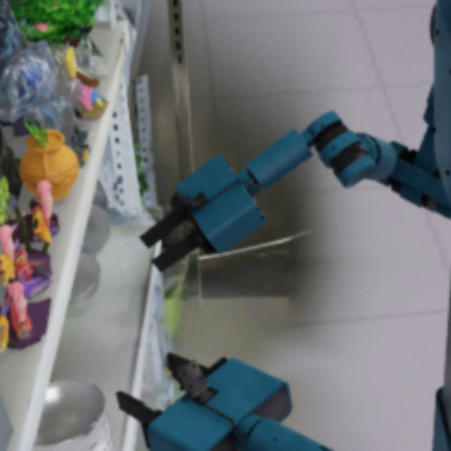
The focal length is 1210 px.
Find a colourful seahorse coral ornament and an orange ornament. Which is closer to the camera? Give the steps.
Colourful seahorse coral ornament: at (16, 325), depth ≈ 128.4 cm
Orange ornament: at (46, 157), depth ≈ 144.7 cm
Compare the depths: 128.4 < 144.7
Closer to the camera: colourful seahorse coral ornament
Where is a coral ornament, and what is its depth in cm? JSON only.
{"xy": [33, 273], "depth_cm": 136.6}
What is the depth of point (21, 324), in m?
1.275
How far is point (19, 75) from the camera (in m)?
1.562
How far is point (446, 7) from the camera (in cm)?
148.8
